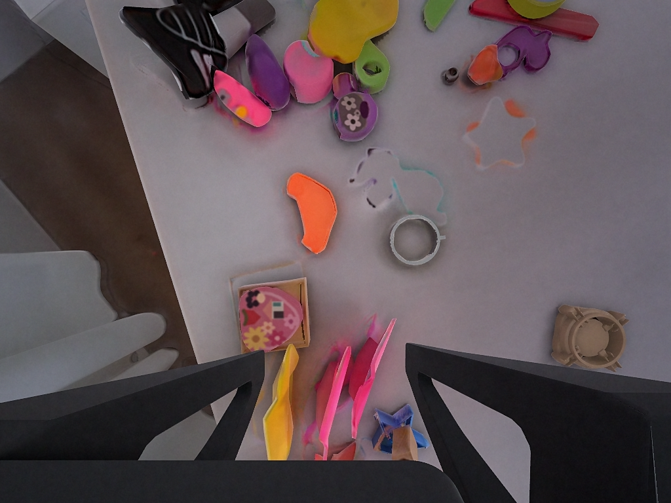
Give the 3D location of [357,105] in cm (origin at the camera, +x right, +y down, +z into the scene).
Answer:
(1.7, -11.5, 15.6)

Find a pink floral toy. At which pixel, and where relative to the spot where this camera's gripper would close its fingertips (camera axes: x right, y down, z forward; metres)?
(278, 302), offset (-0.045, -0.013, 0.059)

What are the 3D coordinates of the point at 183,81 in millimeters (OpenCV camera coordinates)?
(-103, -116, 135)

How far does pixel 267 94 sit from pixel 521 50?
8.44 inches

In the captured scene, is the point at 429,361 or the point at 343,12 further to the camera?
the point at 343,12

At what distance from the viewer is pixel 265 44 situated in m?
0.146

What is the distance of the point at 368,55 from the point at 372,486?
23.0 centimetres

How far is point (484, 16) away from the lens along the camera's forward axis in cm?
16.7

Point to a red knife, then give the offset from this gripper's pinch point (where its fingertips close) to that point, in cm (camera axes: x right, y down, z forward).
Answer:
[574, 27], offset (20.0, -24.1, 6.9)

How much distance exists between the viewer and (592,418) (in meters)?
0.029

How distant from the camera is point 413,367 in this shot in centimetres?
8.7

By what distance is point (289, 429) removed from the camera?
160mm

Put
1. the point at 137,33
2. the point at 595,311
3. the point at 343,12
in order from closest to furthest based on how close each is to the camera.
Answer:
the point at 137,33, the point at 343,12, the point at 595,311

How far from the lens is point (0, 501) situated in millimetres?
19

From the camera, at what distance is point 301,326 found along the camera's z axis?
0.166 metres

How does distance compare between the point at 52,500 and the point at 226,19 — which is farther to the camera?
the point at 226,19

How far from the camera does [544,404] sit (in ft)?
0.115

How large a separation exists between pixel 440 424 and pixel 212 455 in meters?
0.076

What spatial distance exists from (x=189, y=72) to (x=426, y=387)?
9.39 inches
